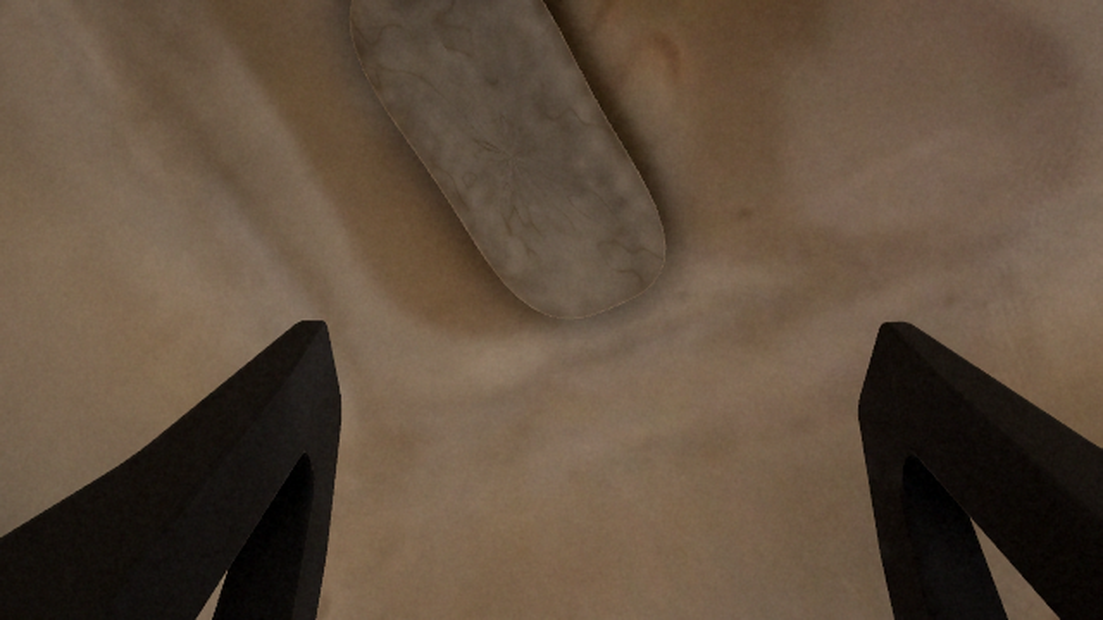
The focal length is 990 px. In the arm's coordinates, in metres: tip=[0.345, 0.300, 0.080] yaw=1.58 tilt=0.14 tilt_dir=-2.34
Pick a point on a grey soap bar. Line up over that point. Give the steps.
Grey soap bar: pixel (564, 204)
Where the gripper would land: (633, 25)
Offset right in the picture ≈ -0.012 m
Offset up in the picture ≈ -0.034 m
Picture right, in the arm's axes = (cos(yaw), sin(yaw)) = (cos(1.58), sin(1.58)) = (-0.009, 1.000)
Picture up, in the arm's axes = (-sin(yaw), cos(yaw)) = (-1.000, -0.009)
Move = offset right × picture right + offset up × picture up = -0.012 × (-0.009, 1.000) + (-0.034) × (-1.000, -0.009) = (0.034, -0.012) m
New position = tip + move = (0.345, 0.300) + (0.034, -0.012) = (0.379, 0.288) m
Length of the move = √(0.034² + (-0.012)²) = 0.036 m
Lined up to begin with (within 0.02 m)? 0.036 ≥ 0.02, so no
